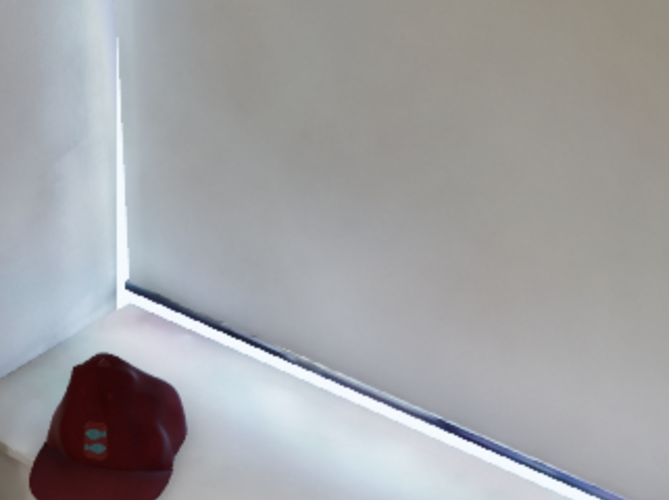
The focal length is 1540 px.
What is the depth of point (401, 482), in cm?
205.8
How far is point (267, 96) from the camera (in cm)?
208.8
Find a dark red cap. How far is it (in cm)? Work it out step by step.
Pixel: (90, 461)
Edges: (52, 419), (172, 468)
Size in the image = √((172 - 52)² + (468 - 419)²) = 130 px
Real size ≈ 18.0 cm
Distance = focal length × real size / size in the image = 1540 × 18.0 / 130 = 213.2 cm
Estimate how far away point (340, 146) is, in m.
2.03
